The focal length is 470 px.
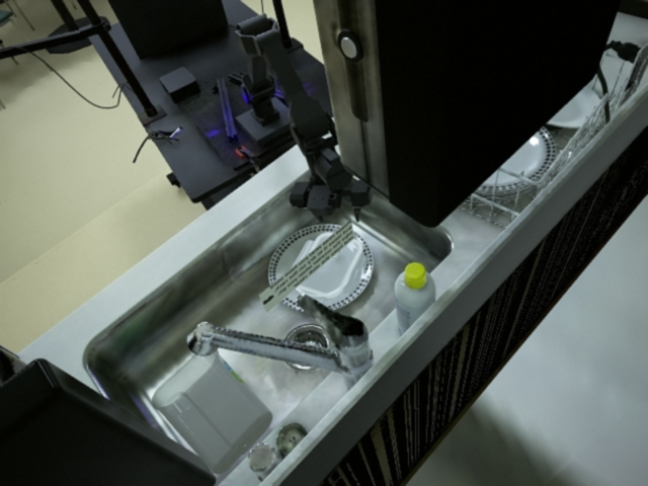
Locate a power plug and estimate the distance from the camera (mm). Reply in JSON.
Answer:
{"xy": [625, 48], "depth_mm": 810}

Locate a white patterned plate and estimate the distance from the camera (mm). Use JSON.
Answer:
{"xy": [291, 253], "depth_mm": 1201}

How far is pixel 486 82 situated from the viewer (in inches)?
17.73

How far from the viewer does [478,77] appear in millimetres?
434

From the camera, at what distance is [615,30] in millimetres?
1323

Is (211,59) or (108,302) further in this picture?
(211,59)

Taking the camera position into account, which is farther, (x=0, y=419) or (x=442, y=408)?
(x=442, y=408)

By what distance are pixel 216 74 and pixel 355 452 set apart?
1.297 meters

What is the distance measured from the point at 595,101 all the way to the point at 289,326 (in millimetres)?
921

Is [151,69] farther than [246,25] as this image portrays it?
Yes

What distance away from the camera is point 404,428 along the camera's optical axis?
1.013 m

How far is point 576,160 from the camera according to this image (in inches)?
33.84

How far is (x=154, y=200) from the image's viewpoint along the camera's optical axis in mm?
2447

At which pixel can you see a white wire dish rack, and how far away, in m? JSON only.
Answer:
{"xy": [574, 152], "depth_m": 0.948}

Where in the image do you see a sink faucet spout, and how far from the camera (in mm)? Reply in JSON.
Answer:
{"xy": [209, 339], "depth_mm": 728}

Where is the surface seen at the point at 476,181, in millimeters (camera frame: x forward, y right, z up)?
(565, 185, 74)

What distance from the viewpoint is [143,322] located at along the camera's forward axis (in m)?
1.046

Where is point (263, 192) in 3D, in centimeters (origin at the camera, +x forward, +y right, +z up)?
(115.6, -15.0, 12.4)

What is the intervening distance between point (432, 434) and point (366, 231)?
2.146 ft

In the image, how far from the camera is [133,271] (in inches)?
42.11

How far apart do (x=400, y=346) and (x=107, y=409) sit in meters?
0.458

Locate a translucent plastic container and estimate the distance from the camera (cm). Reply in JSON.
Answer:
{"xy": [216, 411], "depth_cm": 90.3}
